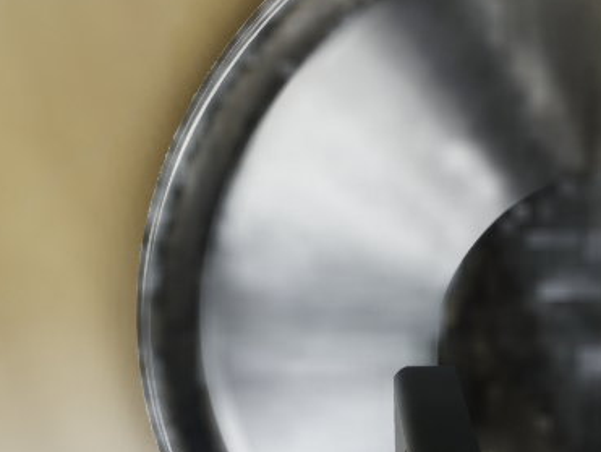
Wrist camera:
In this image, the depth of the spot at (191, 266) is roughly 7.1 inches.
The camera sees the spot at (269, 282) at a depth of 7.1 inches.
In this image, the depth of the spot at (164, 336) is roughly 7.1 inches.
Measured point to point, the spot at (170, 438) and the spot at (191, 266) are 0.9 inches apart.
The range from the camera to the spot at (94, 70) is 7.0 inches.
The spot at (170, 438) appears at a camera distance of 7.3 inches.
The depth of the spot at (47, 269) is 7.3 inches.
The estimated depth of the spot at (201, 284) from the camera is 7.2 inches.
